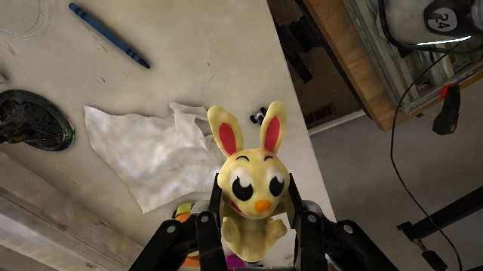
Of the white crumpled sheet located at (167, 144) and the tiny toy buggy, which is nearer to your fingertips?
The tiny toy buggy.
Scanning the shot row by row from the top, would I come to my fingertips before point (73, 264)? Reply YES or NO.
YES.
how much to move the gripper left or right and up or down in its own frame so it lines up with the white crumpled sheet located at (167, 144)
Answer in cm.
11.3 centimeters to the left / 1.4 centimeters down.
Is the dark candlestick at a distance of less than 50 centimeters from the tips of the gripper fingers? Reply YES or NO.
YES.
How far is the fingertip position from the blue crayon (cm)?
21.8 centimeters.
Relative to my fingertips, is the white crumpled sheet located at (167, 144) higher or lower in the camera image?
Higher.
